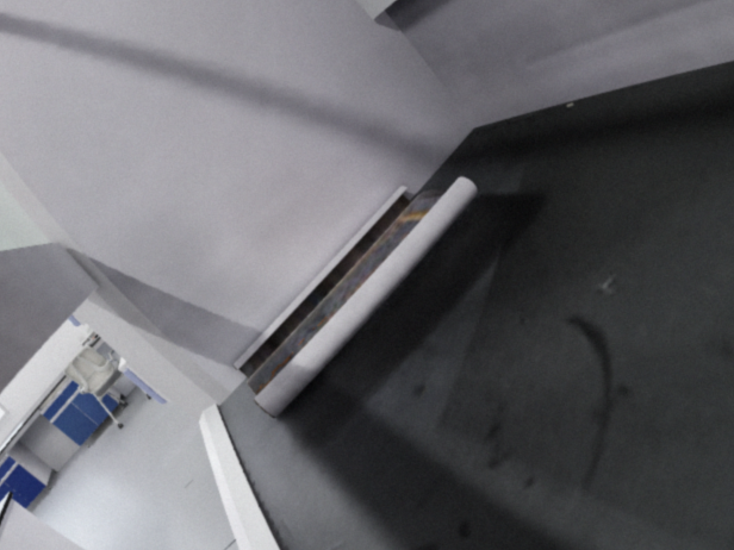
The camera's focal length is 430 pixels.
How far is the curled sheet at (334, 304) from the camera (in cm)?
64.7
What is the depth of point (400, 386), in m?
0.41
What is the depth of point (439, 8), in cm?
68.9
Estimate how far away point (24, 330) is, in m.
0.24
